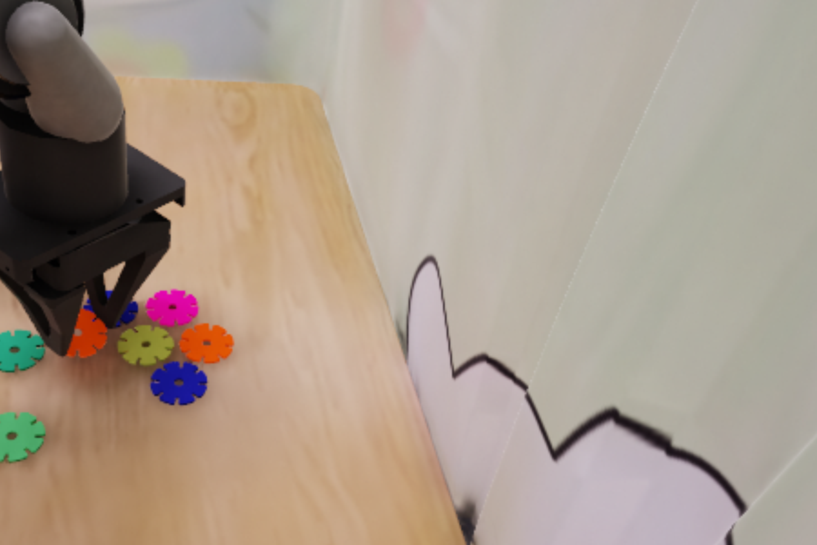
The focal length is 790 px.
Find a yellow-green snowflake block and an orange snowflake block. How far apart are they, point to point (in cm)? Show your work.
Yellow-green snowflake block: pixel (162, 355), depth ≈ 48.0 cm
Orange snowflake block: pixel (193, 344), depth ≈ 49.0 cm
Gap across the image ≈ 1.8 cm
Depth gap = 49.0 − 48.0 = 1.0 cm
Straight-line distance = √(gap across the image² + depth gap²) = √(1.8² + 1.0²) = 2.1 cm
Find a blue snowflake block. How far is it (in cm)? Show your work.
Location: (167, 387)
Edge pixels: (151, 383), (206, 383)
Span in pixels = 206 − 151 = 55 px
Actual span ≈ 3.2 cm
Depth = focal length × actual span ÷ span in pixels = 790 × 3.2 ÷ 55 = 46.0 cm
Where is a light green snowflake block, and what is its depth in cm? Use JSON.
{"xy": [24, 442], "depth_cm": 42.1}
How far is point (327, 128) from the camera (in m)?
0.700
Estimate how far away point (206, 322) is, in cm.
50.9
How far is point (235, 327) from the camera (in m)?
0.510
